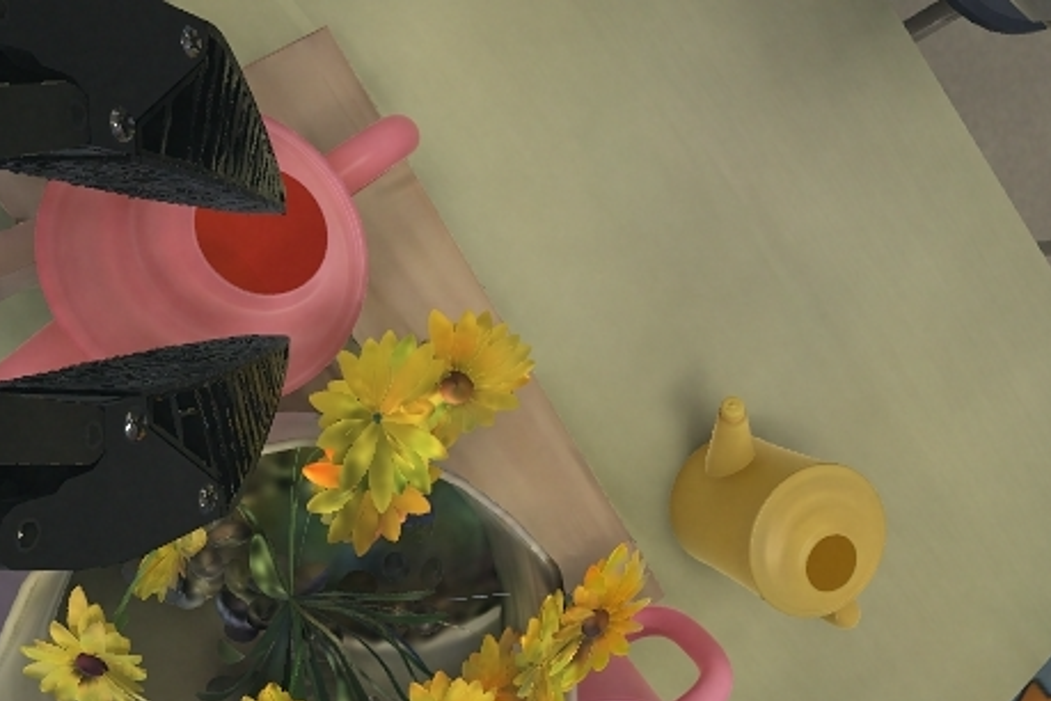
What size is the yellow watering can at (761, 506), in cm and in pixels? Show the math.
Physical span ≈ 14.2 cm
Edges: (687, 460), (871, 574)
Span in pixels = √((871 - 687)² + (574 - 460)²) = 216 px
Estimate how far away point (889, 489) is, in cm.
67.8
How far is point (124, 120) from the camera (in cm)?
12.0
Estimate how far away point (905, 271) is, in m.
0.661
